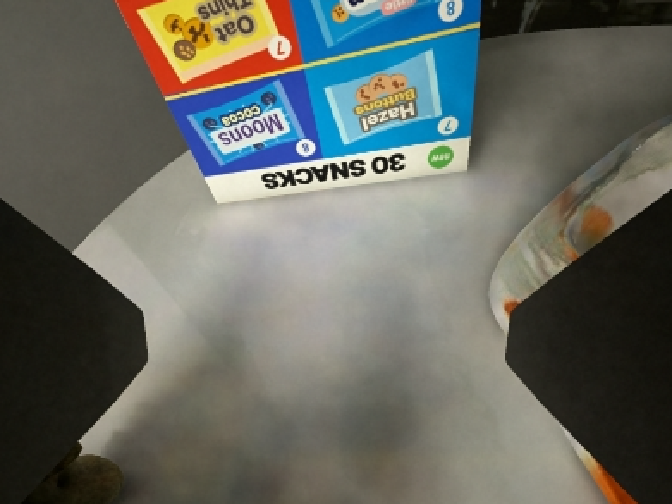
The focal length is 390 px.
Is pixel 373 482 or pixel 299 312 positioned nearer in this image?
pixel 373 482

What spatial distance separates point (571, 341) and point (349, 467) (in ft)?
0.566

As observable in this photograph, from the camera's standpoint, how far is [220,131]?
0.321 meters

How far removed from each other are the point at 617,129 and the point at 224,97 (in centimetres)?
35.1

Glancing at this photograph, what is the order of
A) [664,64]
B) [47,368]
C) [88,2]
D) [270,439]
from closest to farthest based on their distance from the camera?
1. [47,368]
2. [270,439]
3. [664,64]
4. [88,2]

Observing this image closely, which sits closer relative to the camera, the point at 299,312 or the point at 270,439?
the point at 270,439

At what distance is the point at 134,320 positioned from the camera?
2.97 inches

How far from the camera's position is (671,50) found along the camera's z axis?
1.492ft

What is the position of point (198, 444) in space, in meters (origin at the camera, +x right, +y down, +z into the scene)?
(-0.078, 0.108, 0.222)

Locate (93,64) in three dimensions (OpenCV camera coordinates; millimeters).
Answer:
(-351, -271, 551)

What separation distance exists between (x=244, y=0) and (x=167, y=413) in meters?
0.266

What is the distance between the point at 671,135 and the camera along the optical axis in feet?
0.750

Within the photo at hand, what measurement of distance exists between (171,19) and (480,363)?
0.294 m

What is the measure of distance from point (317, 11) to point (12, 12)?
0.446m

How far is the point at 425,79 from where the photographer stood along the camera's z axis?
298 millimetres

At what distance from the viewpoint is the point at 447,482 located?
19.3cm

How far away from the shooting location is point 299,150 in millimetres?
338

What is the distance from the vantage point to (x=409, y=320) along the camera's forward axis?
258 mm

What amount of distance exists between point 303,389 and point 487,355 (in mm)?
110

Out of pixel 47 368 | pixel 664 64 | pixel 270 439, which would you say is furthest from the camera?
pixel 664 64

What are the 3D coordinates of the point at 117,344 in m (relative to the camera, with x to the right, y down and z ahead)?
(-0.039, 0.016, 0.069)

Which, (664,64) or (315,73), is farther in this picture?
(664,64)

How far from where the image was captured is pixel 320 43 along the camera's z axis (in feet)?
0.903
